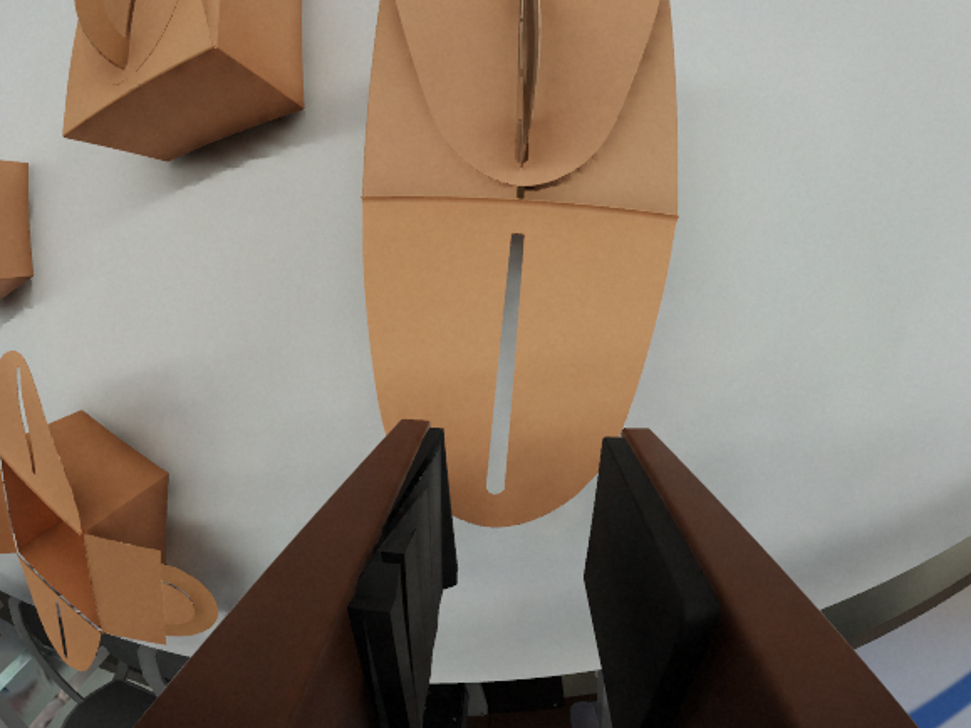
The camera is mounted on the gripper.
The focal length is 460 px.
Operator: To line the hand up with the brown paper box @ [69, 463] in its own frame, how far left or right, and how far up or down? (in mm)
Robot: It's 271 millimeters left and 64 millimeters down.
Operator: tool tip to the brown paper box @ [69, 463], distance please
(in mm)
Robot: Looks like 297 millimeters.
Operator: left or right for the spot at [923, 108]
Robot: The spot at [923, 108]? right.
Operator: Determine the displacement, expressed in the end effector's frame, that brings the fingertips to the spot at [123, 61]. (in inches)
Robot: The gripper should go 6.2 inches left, 5.1 inches up and 2.8 inches forward.
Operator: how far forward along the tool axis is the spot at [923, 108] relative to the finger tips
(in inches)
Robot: 6.2 inches along the approach axis.
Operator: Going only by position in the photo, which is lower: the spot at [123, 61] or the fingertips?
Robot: The fingertips are lower in the photo.
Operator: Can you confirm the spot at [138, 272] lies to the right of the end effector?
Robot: no
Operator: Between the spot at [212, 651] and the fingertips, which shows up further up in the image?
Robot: The fingertips are further up in the image.
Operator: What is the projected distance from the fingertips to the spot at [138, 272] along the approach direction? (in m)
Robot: Estimated 0.156 meters.
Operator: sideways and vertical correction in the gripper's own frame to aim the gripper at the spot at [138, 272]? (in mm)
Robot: To line the gripper up with the spot at [138, 272] in its own frame, it should move 228 millimeters left and 43 millimeters up.
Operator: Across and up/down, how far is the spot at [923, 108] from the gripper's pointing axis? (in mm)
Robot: To line the gripper up with the spot at [923, 108] in its own frame, it should move 273 millimeters right and 162 millimeters up.
